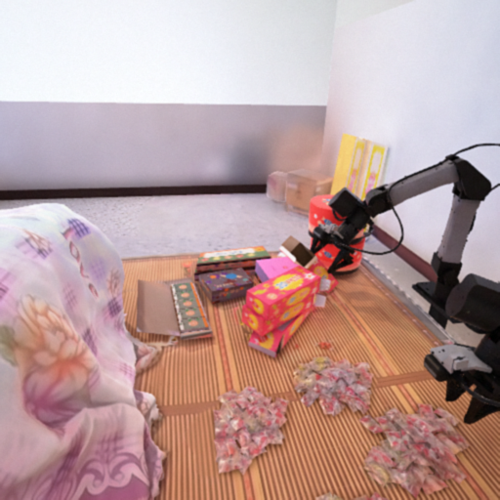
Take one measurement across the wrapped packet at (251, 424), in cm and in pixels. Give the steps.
Real size: about 3.9 cm
Endpoints: (245, 414), (256, 432)
Size in pixels = sqrt((256 - 245)^2 + (432 - 414)^2) = 21 px
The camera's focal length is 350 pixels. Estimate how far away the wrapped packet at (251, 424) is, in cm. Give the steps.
Distance = focal length * real size / size in pixels = 350 * 3.9 / 21 = 65.0 cm
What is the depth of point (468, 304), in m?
0.52
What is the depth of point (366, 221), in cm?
105.8
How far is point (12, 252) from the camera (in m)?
0.52
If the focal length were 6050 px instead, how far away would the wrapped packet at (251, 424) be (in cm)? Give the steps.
Distance = focal length * real size / size in pixels = 6050 * 3.9 / 21 = 1123.6 cm
